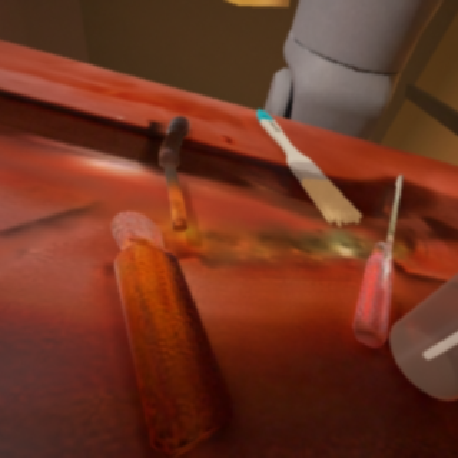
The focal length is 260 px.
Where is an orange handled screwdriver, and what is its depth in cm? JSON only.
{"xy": [153, 318], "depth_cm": 8.2}
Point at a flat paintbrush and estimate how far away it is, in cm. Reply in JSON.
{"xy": [302, 169], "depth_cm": 19.6}
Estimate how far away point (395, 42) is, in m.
0.396
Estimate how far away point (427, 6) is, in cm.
37.3
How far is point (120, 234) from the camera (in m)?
0.106
